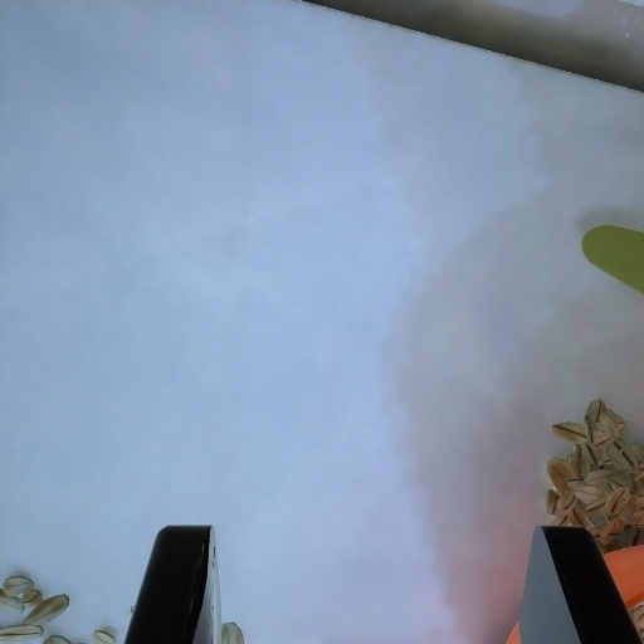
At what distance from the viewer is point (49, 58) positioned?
0.702 feet

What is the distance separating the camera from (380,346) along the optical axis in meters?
0.22

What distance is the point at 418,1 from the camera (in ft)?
0.78

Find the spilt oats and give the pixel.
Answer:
(603,481)

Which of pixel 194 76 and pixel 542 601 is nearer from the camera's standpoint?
pixel 542 601

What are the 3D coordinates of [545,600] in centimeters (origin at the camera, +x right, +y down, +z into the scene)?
(2.7, 3.4, 9.4)

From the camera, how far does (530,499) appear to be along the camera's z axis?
221 millimetres

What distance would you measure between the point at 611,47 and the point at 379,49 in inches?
3.03

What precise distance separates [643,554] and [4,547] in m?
0.17

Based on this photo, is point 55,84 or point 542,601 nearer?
point 542,601

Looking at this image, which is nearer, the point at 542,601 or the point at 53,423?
the point at 542,601

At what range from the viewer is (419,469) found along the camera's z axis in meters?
0.22

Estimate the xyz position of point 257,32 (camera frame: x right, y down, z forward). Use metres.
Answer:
(-0.018, -0.083, 0.219)

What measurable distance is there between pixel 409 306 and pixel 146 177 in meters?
0.08

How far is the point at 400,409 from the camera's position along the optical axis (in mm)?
218

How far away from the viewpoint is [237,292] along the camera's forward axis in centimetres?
21.5

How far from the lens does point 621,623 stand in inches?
3.26

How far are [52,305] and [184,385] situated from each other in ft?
0.14
